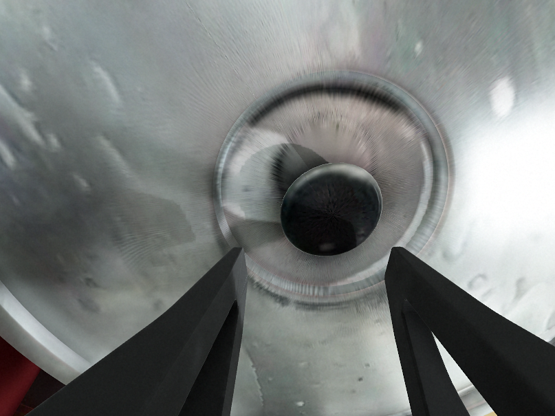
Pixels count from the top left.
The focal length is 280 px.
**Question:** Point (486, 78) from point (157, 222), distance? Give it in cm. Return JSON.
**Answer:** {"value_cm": 12.0}

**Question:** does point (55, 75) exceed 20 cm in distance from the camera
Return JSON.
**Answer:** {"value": false}

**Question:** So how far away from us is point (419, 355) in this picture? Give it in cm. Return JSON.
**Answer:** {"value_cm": 6.7}

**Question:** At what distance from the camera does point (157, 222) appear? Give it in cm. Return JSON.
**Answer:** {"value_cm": 10.6}

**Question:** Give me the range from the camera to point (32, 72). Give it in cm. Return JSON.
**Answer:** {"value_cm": 9.3}

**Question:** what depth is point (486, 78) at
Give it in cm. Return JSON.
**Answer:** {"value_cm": 8.3}

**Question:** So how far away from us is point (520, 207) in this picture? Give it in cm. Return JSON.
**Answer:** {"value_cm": 9.8}

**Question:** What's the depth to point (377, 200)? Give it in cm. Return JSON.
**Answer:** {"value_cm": 8.7}

